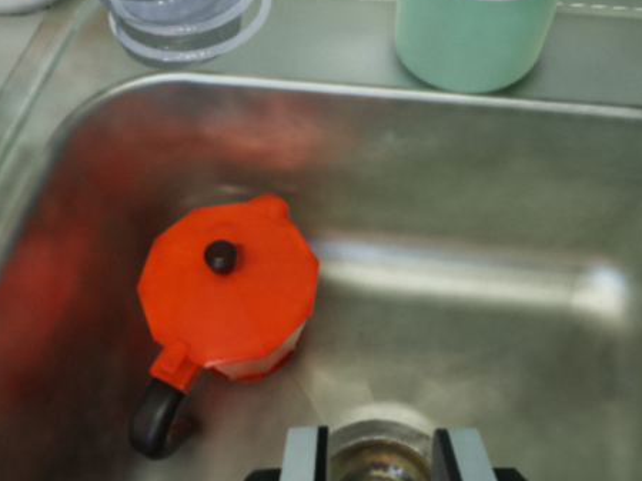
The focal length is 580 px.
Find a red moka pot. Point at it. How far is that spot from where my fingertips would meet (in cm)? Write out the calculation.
Where the fingertips would meet: pixel (383, 474), depth ≈ 9.9 cm
Red moka pot: pixel (241, 321), depth ≈ 32.1 cm
Forward = object depth - fingertip depth = 32.1 - 9.9 = 22.2 cm
Right of the fingertips ≈ -6.5 cm
Down from the fingertips ≈ 1.8 cm
Total distance = √(forward² + right² + down²) = √(22.2² + (-6.5)² + 1.8²) = 23.2 cm
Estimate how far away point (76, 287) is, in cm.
32.0
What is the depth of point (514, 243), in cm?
41.7
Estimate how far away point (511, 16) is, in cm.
26.1
